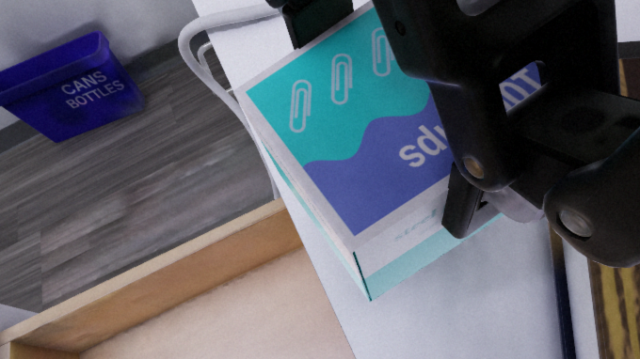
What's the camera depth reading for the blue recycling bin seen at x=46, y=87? approximately 1.43 m
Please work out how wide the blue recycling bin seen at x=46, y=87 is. approximately 0.48 m
